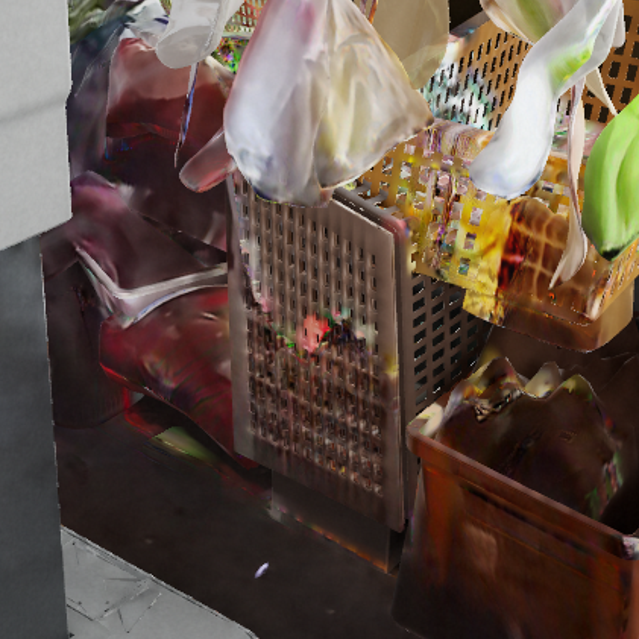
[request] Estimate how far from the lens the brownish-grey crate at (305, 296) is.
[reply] 170 cm
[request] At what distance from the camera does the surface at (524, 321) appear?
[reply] 155 cm
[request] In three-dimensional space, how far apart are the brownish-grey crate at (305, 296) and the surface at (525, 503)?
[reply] 37 cm
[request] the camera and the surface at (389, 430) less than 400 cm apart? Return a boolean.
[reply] true
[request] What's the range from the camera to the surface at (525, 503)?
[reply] 160 cm
